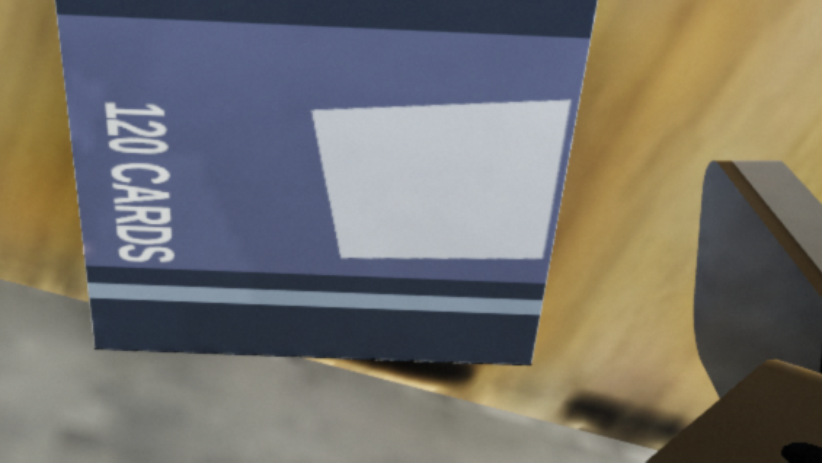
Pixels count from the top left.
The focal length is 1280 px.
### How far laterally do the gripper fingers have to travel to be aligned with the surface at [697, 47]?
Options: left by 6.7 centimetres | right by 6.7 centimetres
right by 6.7 centimetres

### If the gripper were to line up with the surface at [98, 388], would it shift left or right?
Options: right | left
left

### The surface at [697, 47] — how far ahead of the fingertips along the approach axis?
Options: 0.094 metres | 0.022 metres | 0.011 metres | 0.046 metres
0.094 metres

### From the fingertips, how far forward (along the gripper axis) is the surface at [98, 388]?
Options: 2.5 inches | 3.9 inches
3.9 inches

